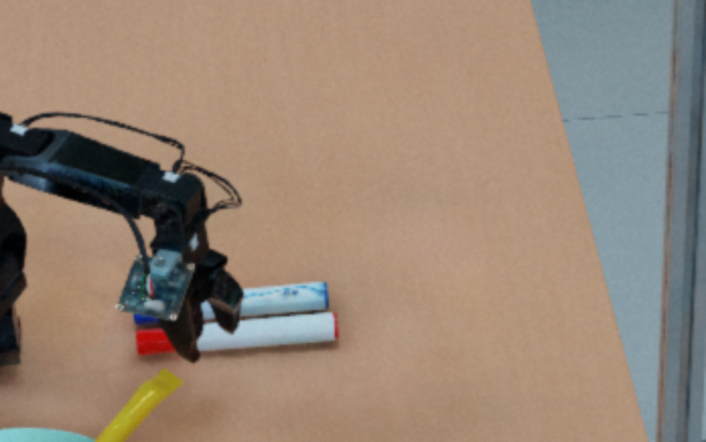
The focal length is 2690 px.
(1) depth from camera for the spot at pixel (256,13)
Solution: About 2.07 m.
(2) Distance of the spot at pixel (171,355) relative to the spot at pixel (169,39)?
Solution: About 0.38 m.
(3) If I'm looking through this camera, how far away is the spot at pixel (3,380)?
Solution: About 1.72 m.
